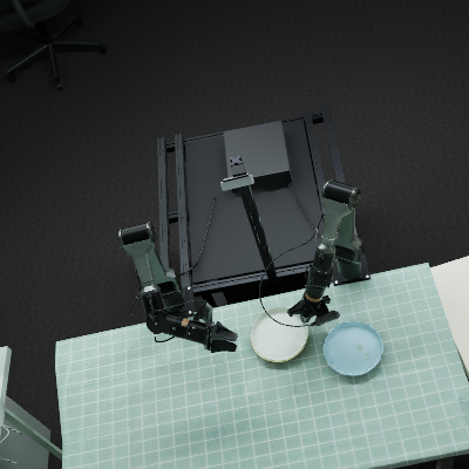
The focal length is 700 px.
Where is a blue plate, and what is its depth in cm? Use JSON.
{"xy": [348, 340], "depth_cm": 219.1}
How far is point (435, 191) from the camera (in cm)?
339.3
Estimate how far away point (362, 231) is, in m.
3.325
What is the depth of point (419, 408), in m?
2.041
